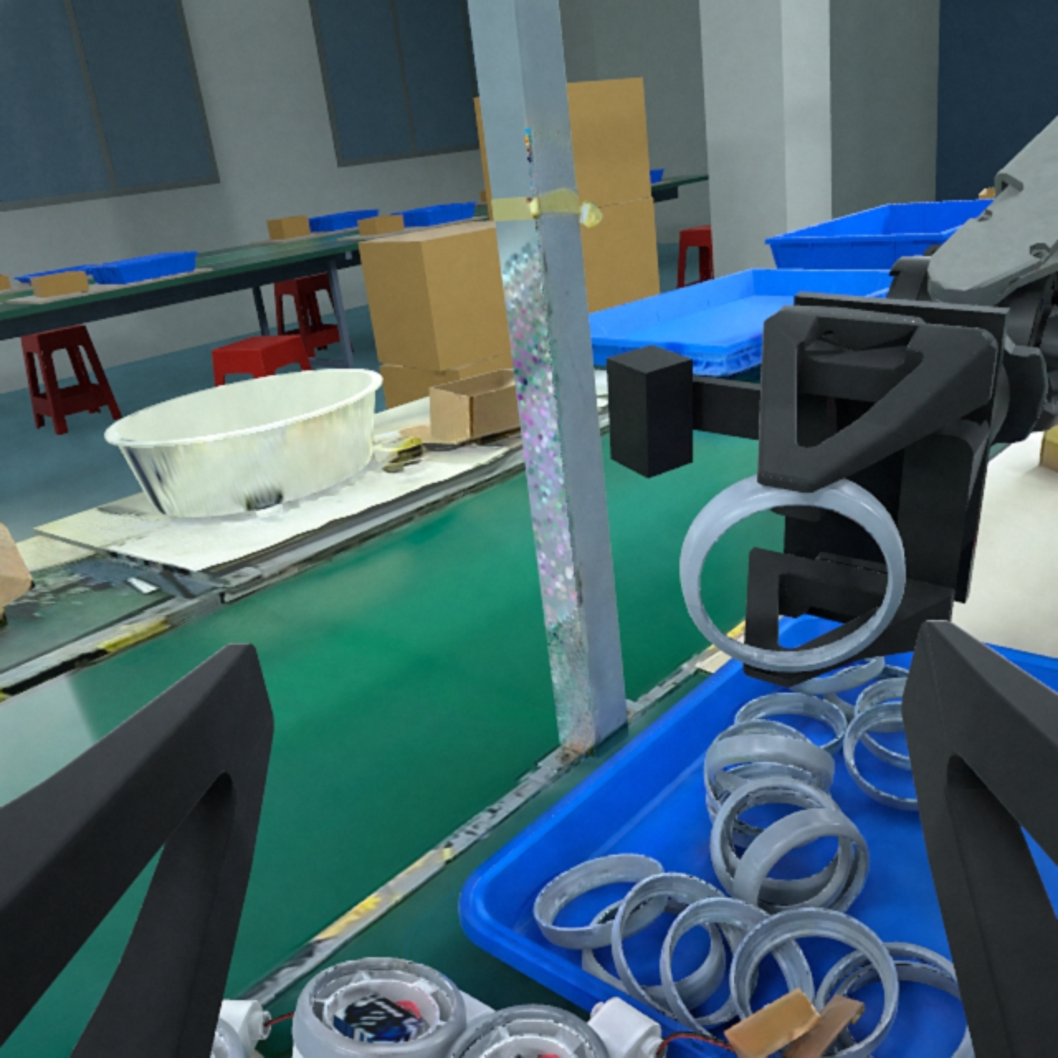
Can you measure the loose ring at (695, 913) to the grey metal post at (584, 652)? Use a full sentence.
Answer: The actual distance between the loose ring at (695, 913) and the grey metal post at (584, 652) is close to 0.170 m.
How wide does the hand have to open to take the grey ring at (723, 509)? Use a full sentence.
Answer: The breadth of the grey ring at (723, 509) is about 0.059 m.
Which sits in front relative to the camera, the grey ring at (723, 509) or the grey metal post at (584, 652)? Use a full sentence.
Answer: Of the grey ring at (723, 509) and the grey metal post at (584, 652), nearest the camera position is the grey ring.
